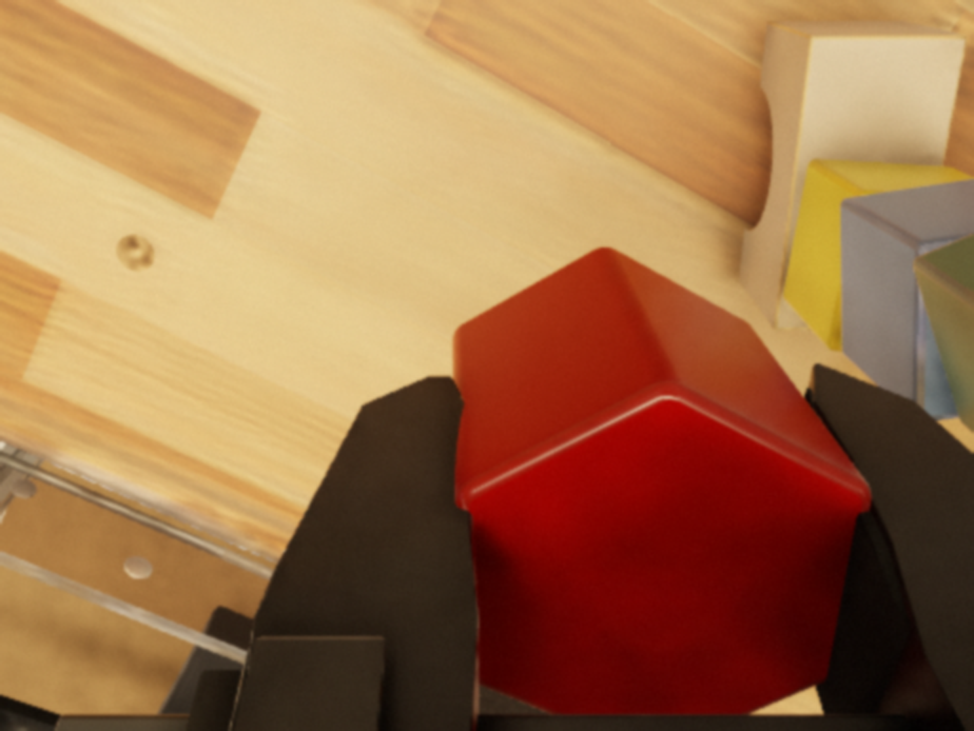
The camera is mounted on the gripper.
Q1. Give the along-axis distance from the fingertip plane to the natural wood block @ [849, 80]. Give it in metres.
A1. About 0.097 m, forward only.

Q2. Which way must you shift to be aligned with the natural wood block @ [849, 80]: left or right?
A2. From what I can see, right.

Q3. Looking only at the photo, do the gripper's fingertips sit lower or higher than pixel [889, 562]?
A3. In the photo, the gripper's fingertips appear higher than pixel [889, 562].

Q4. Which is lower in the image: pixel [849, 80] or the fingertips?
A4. In the image, the fingertips appear lower than pixel [849, 80].

